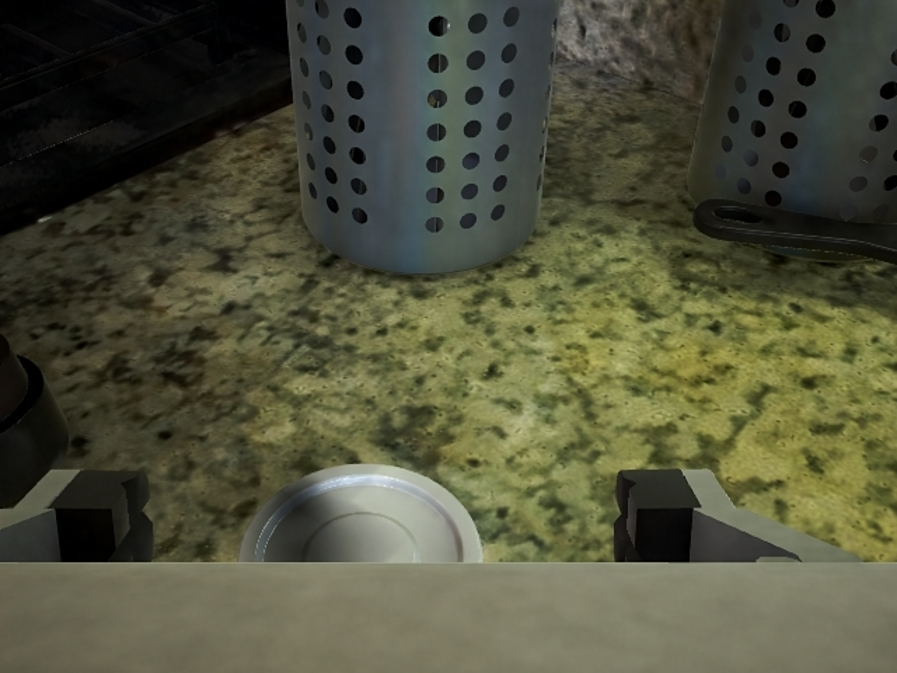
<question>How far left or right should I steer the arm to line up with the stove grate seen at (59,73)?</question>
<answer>left: 7.4 in</answer>
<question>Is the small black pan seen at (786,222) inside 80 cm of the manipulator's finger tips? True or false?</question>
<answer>true</answer>
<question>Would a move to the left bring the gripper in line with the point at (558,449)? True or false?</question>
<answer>false</answer>
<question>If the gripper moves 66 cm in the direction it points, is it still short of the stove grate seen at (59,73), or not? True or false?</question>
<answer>false</answer>
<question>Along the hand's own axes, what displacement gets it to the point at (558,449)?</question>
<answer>right: 2.1 in, down: 2.8 in, forward: 7.7 in</answer>
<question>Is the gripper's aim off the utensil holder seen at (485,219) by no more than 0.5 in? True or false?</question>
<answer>false</answer>
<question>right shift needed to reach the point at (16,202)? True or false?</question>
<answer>false</answer>
